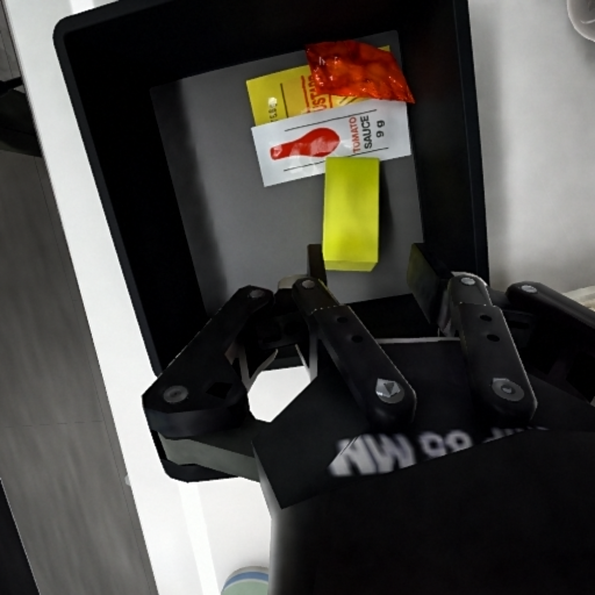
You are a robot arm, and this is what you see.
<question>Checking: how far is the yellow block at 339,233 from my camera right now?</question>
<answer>about 193 mm</answer>
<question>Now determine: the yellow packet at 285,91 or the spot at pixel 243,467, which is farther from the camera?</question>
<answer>the yellow packet at 285,91</answer>
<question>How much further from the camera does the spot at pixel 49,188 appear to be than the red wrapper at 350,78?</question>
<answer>about 901 mm</answer>
